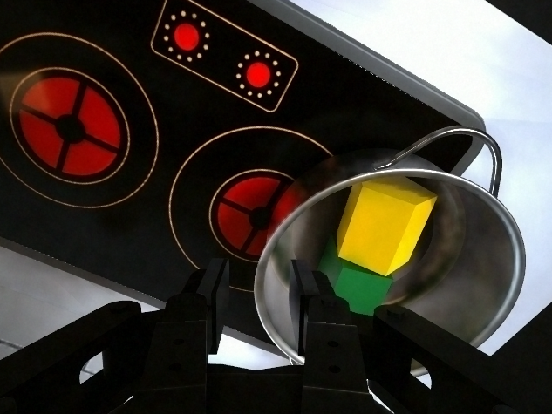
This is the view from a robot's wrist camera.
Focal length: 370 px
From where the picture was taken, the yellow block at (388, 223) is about 6.7 inches away.
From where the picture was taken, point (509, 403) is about 2.9 inches away.
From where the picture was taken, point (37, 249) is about 8.8 inches away.
